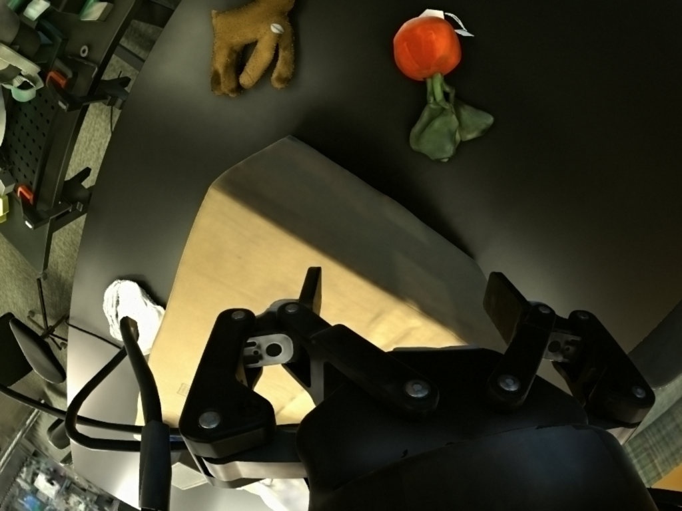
Find the distance between point (291, 476) and the camera. Use a full sentence. -> From the viewpoint of this photo, point (291, 476) is 2.7 inches away.
Find the distance between the brown moose at (266, 14) and the camera. Use a full sentence. -> From the viewpoint of this photo, the brown moose at (266, 14) is 12.4 inches away.
Find the distance between point (604, 207) and the camera. Use a full sentence. -> From the viewpoint of this photo, point (604, 207) is 17.1 inches away.
Find the distance between point (221, 183) and the camera. Use a full sentence. -> From the viewpoint of this photo, point (221, 183) is 8.0 inches away.
Find the distance between point (156, 362) and the camera. Use a full sentence. -> From the viewpoint of this photo, point (156, 362) is 10.8 inches away.
Find the distance between point (338, 358) and the camera. Use a full sentence. -> From the viewpoint of this photo, point (338, 358) is 3.4 inches away.
camera to point (173, 466) distance pls
Use a full sentence. -> The range from the camera to point (173, 466) is 11.9 inches.
Estimate the distance from the camera to point (355, 106). Use a full sentence. -> Point (355, 106) appears at a camera distance of 15.9 inches.
